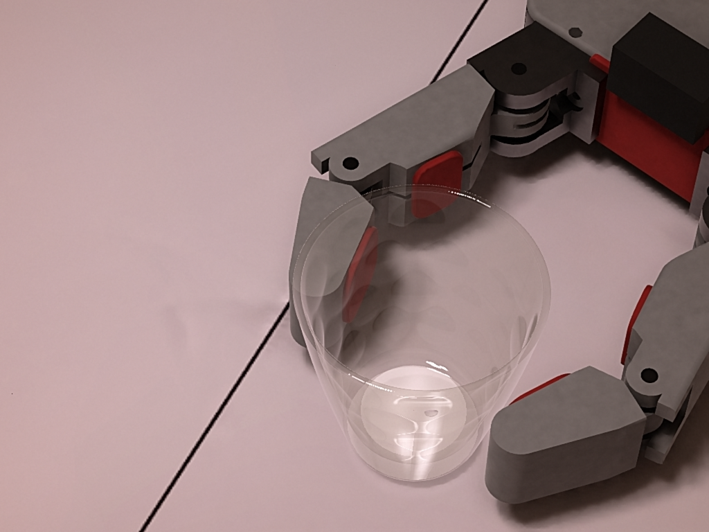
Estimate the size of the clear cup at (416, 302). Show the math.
Real size ≈ 9.1 cm
Edges: (341, 429), (480, 197)
Size in pixels = sqrt((480 - 341)^2 + (429 - 197)^2) = 270 px
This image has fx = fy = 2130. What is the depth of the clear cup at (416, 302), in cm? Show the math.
Depth = focal length * real size / size in pixels = 2130 * 9.1 / 270 = 71.8 cm
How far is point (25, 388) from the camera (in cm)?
78.0
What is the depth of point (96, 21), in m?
0.883
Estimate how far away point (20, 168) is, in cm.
83.8
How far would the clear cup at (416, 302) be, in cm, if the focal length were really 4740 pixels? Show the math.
Depth = focal length * real size / size in pixels = 4740 * 9.1 / 270 = 159.8 cm
